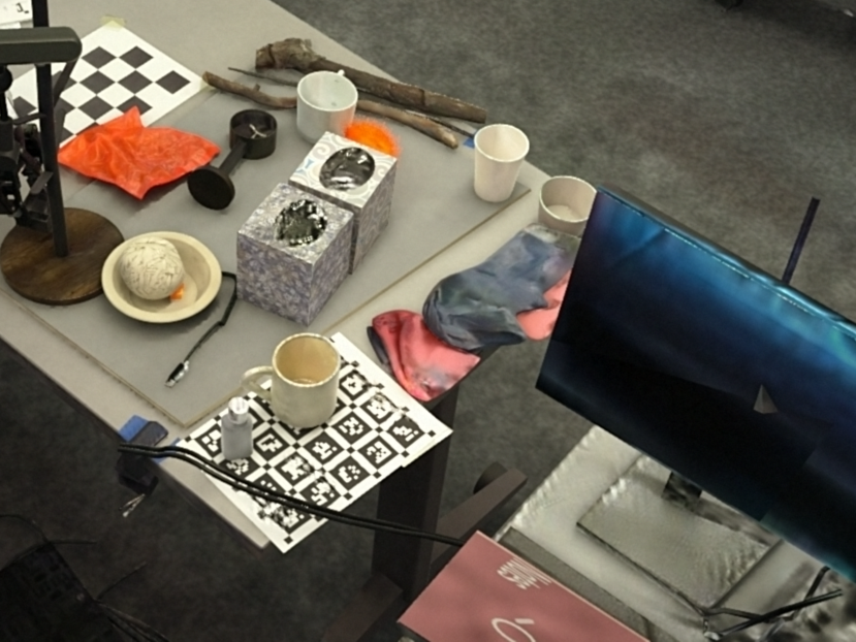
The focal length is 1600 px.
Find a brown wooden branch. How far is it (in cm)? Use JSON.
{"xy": [291, 46], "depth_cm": 247.2}
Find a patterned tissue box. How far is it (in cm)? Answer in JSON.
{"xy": [276, 247], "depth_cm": 206.6}
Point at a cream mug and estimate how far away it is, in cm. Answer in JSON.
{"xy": [293, 360], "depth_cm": 205.6}
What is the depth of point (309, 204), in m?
2.125
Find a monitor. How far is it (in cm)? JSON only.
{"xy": [724, 429], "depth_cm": 175.7}
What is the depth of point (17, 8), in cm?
253.9
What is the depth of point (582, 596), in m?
1.889
